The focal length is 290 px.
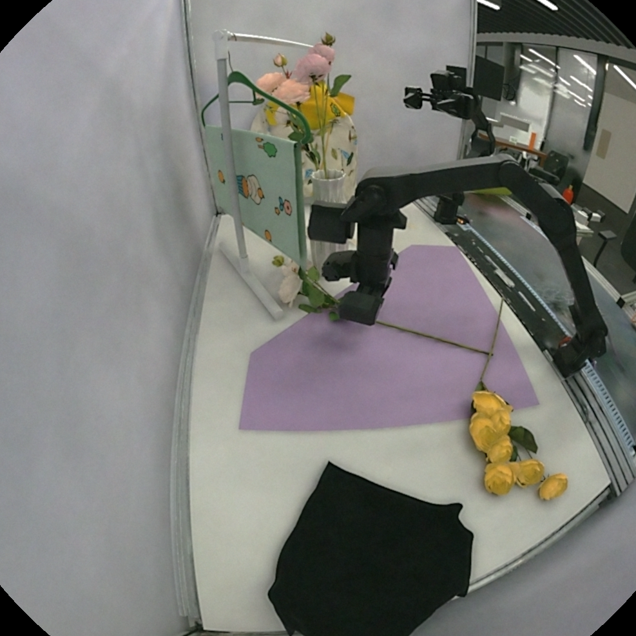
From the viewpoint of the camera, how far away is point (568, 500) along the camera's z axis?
27.2cm

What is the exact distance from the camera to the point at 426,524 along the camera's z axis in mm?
290

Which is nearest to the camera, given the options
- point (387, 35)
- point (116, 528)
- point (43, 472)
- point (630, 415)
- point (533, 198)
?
point (43, 472)

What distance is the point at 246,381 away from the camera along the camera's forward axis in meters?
0.477

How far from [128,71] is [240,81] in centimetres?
21.9

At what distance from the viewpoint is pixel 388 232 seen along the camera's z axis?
1.304ft

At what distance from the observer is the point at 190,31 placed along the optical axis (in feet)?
1.658

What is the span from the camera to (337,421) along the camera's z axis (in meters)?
0.421

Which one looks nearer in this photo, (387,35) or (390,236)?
(390,236)

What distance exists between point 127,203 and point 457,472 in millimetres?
665

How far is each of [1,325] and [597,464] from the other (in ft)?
2.721

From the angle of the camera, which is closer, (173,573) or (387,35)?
(173,573)

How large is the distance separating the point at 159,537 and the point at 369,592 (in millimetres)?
291

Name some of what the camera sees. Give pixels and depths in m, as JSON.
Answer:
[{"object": "clothes rack", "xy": [270, 305], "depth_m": 0.579}, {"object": "yellow rose stem", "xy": [488, 439], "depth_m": 0.340}, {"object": "pink rose stem", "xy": [319, 62], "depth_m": 0.379}, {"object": "white rose stem", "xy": [289, 269], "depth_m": 0.628}]

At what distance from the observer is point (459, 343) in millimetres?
515

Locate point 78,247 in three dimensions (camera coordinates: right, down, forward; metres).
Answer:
(-0.284, -0.084, 0.251)

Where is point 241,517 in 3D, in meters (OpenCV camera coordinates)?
(-0.106, 0.275, 0.319)

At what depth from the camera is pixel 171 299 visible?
54.7cm
